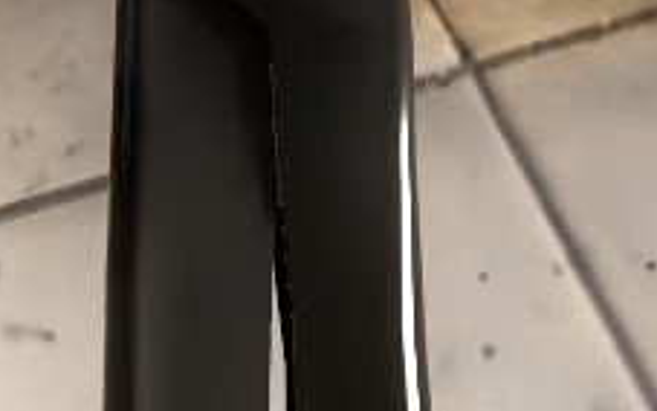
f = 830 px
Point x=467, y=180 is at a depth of twenty-one centimetres.
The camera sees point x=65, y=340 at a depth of nineteen centimetres.
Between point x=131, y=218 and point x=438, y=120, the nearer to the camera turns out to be point x=131, y=218.
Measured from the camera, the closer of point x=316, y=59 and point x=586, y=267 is point x=316, y=59.
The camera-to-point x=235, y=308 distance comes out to eight centimetres.
